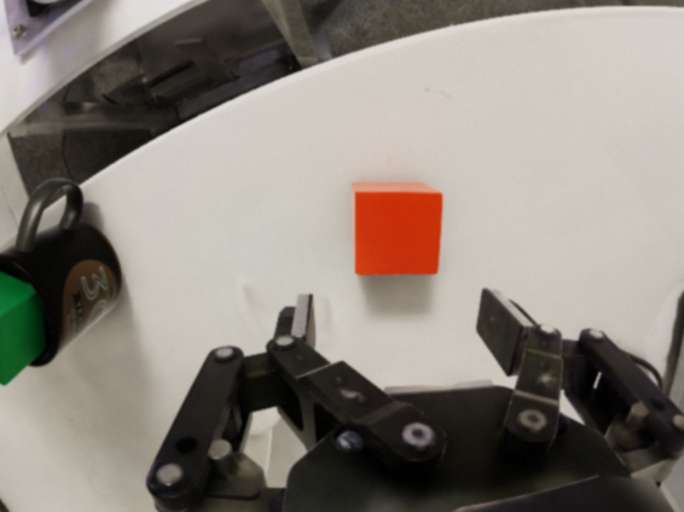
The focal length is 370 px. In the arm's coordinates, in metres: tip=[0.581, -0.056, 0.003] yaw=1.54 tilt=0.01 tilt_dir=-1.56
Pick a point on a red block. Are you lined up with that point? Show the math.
Red block: at (412, 222)
Where the gripper would land: (384, 265)
Gap right in the image ≈ 0.015 m
Gap up in the image ≈ 0.024 m
Image right, in the arm's axes = (cos(yaw), sin(yaw)) = (cos(1.54), sin(1.54)) = (0.031, 1.000)
Image up, in the arm's axes = (-sin(yaw), cos(yaw)) = (-1.000, 0.031)
Move = gap right × image right + gap up × image up = 0.015 × (0.031, 1.000) + 0.024 × (-1.000, 0.031) = (-0.024, 0.016) m
Goal = tip + move = (0.581, -0.056) + (-0.024, 0.016) = (0.557, -0.040) m
Length of the move = √((-0.024)² + 0.016²) = 0.029 m
Lined up (within 0.02 m)? 0.029 ≥ 0.02, so no
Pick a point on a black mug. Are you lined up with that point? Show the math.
Black mug: at (67, 274)
Where the gripper would land: (384, 265)
Gap right in the image ≈ -0.207 m
Gap up in the image ≈ 0.004 m
Image right, in the arm's axes = (cos(yaw), sin(yaw)) = (cos(1.54), sin(1.54)) = (0.031, 1.000)
Image up, in the arm's axes = (-sin(yaw), cos(yaw)) = (-1.000, 0.031)
Move = gap right × image right + gap up × image up = -0.207 × (0.031, 1.000) + 0.004 × (-1.000, 0.031) = (-0.010, -0.207) m
Goal = tip + move = (0.581, -0.056) + (-0.010, -0.207) = (0.571, -0.263) m
Length of the move = √((-0.010)² + (-0.207)²) = 0.207 m
Lined up (within 0.02 m)? 0.207 ≥ 0.02, so no
